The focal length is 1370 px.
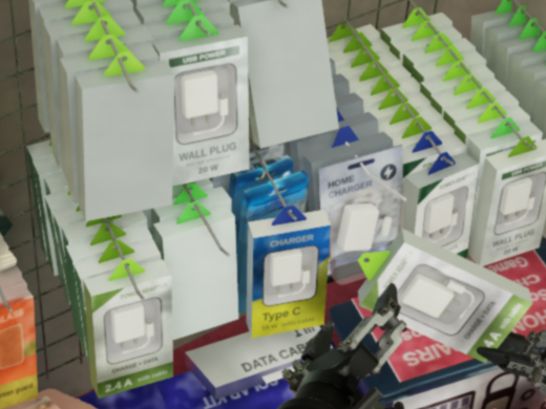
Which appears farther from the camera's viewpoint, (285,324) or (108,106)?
(285,324)

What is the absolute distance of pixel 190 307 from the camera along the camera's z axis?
1.585 m

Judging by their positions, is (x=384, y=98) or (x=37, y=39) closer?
(x=37, y=39)

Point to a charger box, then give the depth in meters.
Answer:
[444, 307], 1.449 meters

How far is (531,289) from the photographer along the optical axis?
72.83 inches

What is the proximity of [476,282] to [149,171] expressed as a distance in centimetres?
36.0

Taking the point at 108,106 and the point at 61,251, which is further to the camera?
the point at 61,251

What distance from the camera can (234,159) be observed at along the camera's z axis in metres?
1.448

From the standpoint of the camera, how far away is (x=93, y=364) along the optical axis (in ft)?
4.980

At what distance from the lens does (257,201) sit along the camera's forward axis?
5.125 ft

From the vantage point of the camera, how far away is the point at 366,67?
1733 mm

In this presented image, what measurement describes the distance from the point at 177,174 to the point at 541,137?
49.5cm

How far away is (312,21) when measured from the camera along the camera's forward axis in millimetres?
1462

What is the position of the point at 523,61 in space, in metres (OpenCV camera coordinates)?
(0.318, -0.182, 1.732)

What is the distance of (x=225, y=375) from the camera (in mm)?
1740

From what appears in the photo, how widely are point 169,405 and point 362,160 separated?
41.0 cm

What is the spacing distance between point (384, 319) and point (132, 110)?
0.321 meters

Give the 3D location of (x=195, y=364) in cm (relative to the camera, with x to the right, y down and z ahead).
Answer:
(-9.9, 20.5, 175.1)
